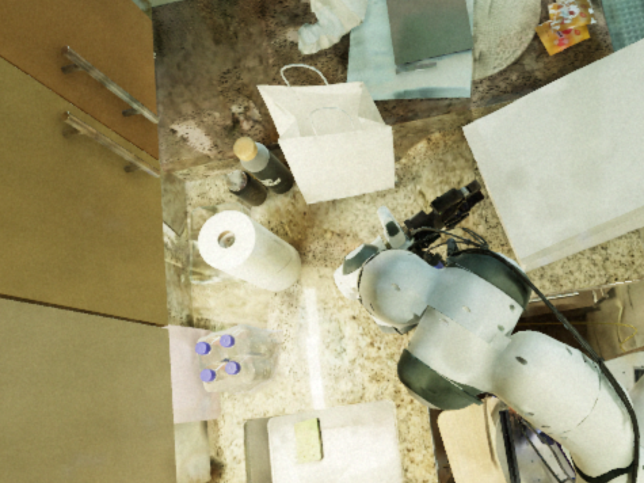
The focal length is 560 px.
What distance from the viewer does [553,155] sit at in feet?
3.563

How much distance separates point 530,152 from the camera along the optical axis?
1106 millimetres

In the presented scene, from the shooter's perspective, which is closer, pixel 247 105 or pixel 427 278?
pixel 427 278

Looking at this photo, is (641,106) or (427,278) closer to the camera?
(427,278)

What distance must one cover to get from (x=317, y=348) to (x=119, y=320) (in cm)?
69.7

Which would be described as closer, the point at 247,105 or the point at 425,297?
the point at 425,297

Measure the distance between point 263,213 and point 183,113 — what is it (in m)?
0.336

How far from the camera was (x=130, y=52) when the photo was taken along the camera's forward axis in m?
0.984

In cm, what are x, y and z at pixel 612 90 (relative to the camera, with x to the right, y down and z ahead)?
(58.6, -30.2, 106.6)

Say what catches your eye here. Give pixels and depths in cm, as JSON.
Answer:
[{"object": "white rectangular box", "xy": [609, 158], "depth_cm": 104.1}]

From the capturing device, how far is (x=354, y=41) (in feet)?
4.851

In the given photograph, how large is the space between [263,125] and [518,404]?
107.7 centimetres

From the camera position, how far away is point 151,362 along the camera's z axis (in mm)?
847

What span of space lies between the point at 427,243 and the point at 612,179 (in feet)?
1.253

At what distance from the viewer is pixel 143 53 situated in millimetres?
1020

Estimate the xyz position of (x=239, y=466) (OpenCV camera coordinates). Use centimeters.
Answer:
(-19.4, 56.3, 141.6)

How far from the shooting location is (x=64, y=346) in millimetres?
701

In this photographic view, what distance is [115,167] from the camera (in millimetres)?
875
